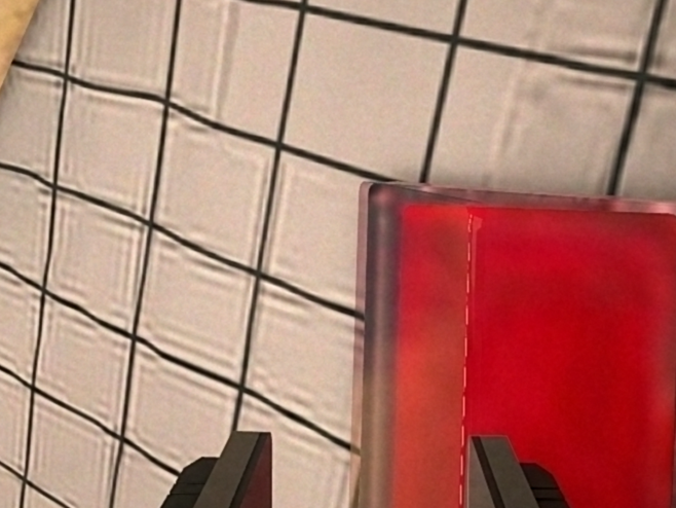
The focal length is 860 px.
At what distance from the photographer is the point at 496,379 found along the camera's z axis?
7.77 inches

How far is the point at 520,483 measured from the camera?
0.132 meters

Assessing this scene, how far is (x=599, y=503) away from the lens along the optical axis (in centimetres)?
18.5

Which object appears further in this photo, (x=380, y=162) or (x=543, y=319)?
(x=380, y=162)

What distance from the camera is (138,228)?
281 mm

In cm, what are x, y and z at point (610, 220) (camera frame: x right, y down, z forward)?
(5.7, -0.7, 17.7)

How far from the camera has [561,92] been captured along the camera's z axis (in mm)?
192

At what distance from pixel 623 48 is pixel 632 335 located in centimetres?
6.2

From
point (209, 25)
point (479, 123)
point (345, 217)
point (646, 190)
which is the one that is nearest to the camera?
point (646, 190)

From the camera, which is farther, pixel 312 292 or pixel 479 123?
pixel 312 292

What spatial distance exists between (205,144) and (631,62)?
129 mm

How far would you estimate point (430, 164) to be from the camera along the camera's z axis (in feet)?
0.703

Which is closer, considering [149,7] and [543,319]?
[543,319]

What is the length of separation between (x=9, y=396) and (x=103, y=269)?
0.257ft

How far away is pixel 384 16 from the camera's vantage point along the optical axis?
0.713 feet

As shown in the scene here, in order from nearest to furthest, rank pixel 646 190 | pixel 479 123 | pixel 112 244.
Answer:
pixel 646 190 → pixel 479 123 → pixel 112 244

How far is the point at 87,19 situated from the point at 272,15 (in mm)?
77

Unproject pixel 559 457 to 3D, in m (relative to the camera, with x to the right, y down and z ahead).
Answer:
(0.050, 0.046, 0.190)

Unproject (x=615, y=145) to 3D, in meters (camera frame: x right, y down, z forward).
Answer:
(0.061, -0.024, 0.186)

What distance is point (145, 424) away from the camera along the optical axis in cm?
29.1

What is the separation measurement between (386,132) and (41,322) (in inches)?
6.42

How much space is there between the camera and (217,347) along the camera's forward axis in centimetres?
26.6

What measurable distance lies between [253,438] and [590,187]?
94 millimetres
